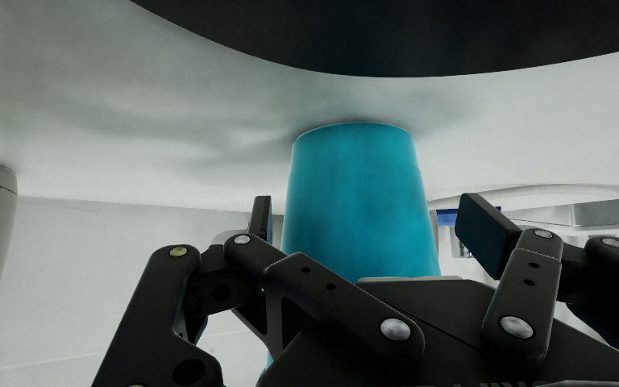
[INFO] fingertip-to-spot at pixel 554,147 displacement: 11.6 cm right, then 1.7 cm up, then 3.1 cm forward
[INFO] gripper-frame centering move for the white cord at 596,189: 22.7 cm right, then 4.4 cm down
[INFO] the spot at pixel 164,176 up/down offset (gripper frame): 1.7 cm down
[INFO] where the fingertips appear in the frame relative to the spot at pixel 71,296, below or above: above
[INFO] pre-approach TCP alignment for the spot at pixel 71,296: 24.8 cm left, then 15.1 cm down
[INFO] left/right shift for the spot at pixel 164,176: 12.7 cm left
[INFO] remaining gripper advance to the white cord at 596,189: 11.0 cm
